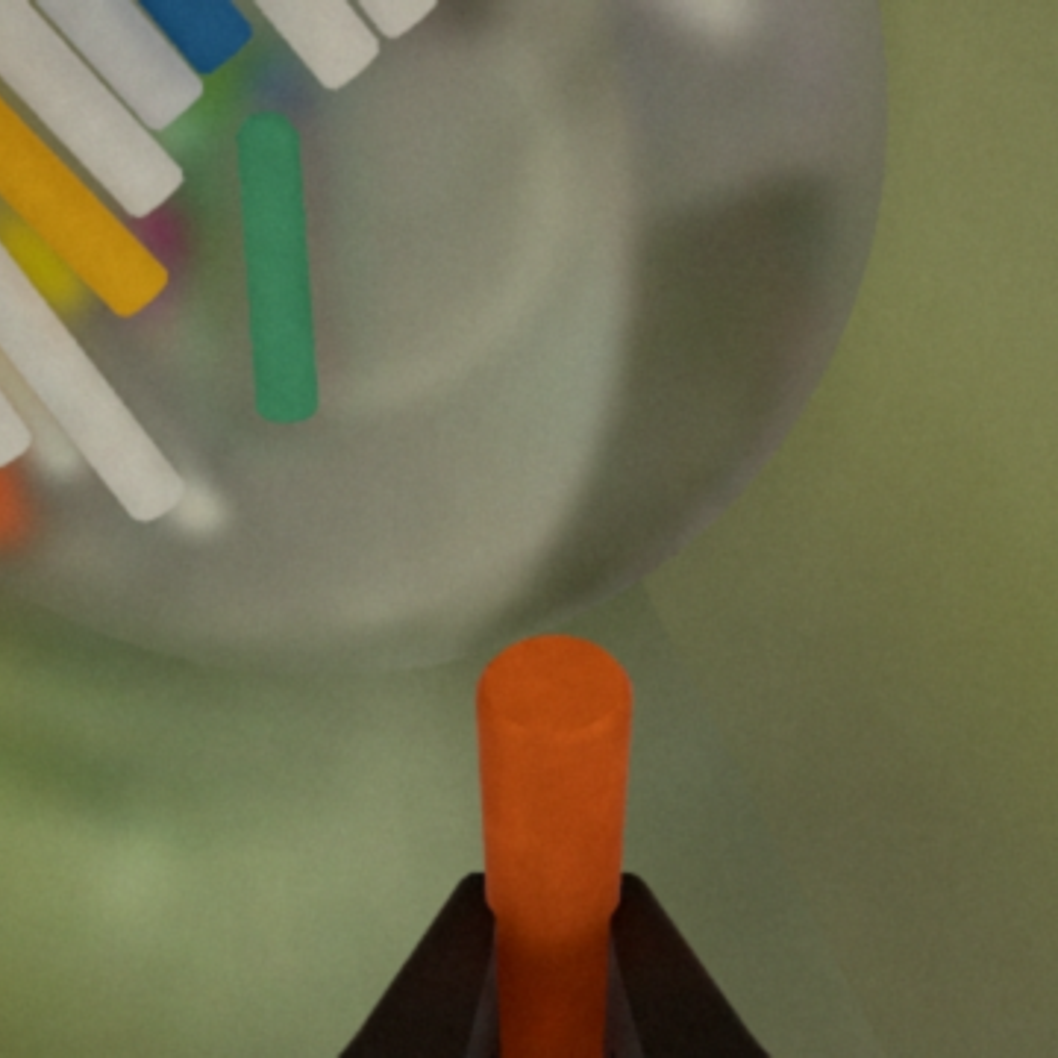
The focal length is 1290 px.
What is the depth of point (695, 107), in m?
0.192
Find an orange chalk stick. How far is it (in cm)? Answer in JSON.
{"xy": [542, 839], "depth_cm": 9.3}
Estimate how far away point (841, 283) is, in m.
0.210
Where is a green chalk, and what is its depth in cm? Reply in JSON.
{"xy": [274, 280], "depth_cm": 18.6}
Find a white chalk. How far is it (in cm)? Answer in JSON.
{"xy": [136, 462], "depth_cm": 19.6}
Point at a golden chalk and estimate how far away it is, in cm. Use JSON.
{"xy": [57, 195], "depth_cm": 17.6}
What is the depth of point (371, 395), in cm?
20.6
